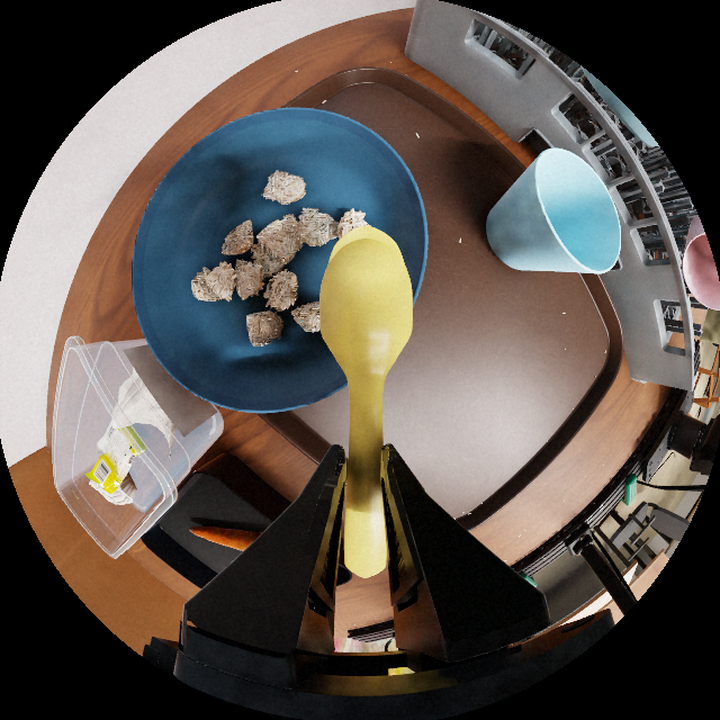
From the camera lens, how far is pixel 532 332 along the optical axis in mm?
179

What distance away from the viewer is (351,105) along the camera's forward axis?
0.463 feet

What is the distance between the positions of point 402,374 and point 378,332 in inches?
4.33

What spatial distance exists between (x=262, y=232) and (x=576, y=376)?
0.302m

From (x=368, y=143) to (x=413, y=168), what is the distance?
5.6 cm

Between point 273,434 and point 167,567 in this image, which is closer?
point 273,434

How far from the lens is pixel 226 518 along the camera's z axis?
0.733 feet

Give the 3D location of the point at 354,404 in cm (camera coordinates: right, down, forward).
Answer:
(-0.2, 1.6, 8.9)

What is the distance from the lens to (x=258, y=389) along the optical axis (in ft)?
0.520

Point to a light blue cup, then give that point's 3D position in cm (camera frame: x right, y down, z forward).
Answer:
[560,221], at (15.2, -10.5, 12.9)

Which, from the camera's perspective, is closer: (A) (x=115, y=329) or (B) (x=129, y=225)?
(B) (x=129, y=225)

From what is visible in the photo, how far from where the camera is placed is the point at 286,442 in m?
0.205

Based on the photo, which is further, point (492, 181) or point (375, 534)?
point (492, 181)

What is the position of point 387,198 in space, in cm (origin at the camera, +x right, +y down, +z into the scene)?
(1.8, -10.6, 14.2)

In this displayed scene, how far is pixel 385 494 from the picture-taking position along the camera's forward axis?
0.267 feet

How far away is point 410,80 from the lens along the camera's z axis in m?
0.121

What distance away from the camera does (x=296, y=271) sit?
0.170 meters

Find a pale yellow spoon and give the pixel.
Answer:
[372, 287]

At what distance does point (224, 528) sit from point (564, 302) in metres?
0.434
